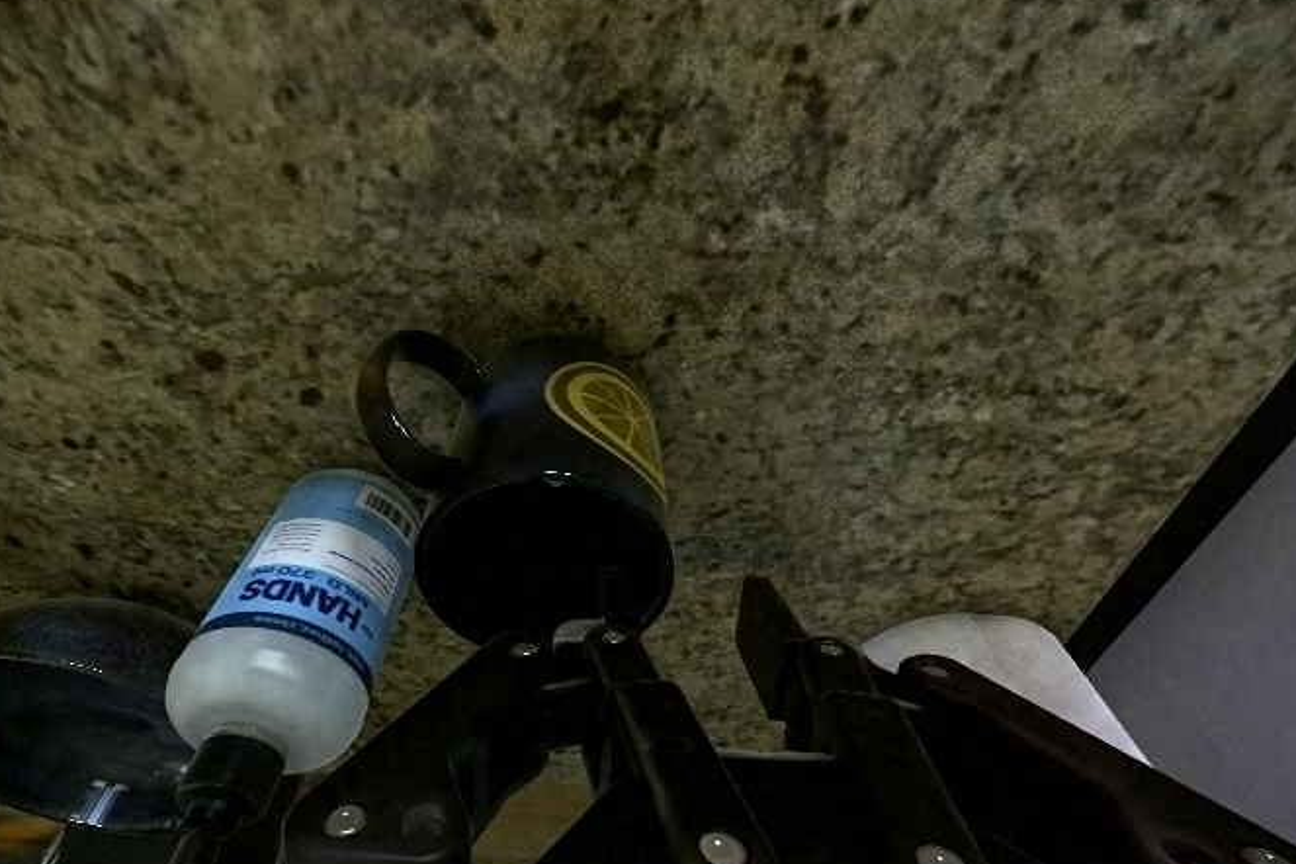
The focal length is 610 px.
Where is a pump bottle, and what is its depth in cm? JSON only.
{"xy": [290, 669], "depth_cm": 20.0}
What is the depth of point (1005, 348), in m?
0.243
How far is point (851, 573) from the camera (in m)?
0.322
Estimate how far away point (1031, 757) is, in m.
0.101
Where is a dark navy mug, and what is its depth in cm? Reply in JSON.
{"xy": [495, 475], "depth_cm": 17.0}
